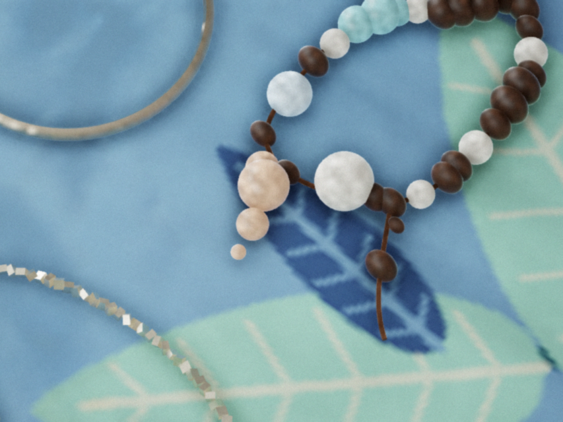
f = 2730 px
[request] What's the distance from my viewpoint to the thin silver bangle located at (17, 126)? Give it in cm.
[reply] 64.1 cm
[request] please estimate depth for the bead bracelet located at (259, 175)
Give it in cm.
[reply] 62.8 cm
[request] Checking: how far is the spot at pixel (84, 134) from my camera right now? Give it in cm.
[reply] 64.0 cm
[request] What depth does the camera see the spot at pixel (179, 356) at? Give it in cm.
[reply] 61.7 cm
